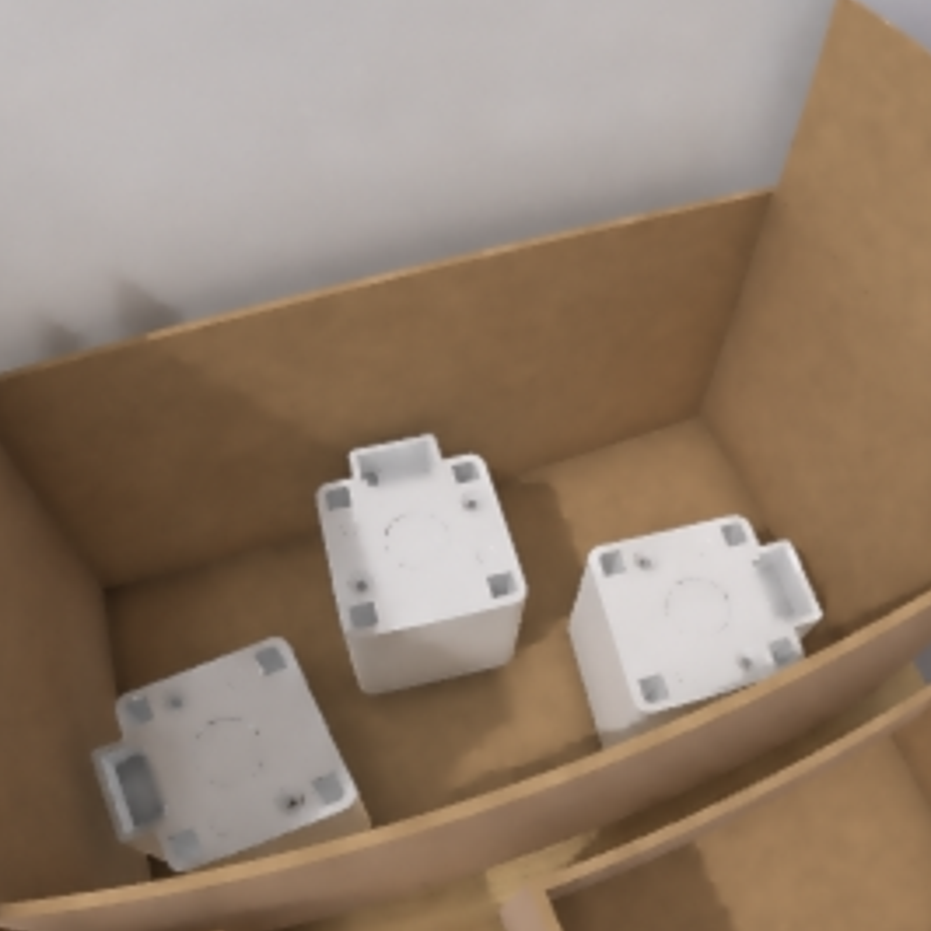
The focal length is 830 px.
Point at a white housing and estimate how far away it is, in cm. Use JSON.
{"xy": [390, 568], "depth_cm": 25.0}
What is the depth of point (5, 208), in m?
0.202
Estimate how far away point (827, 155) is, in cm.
23.2
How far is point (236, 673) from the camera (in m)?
0.227
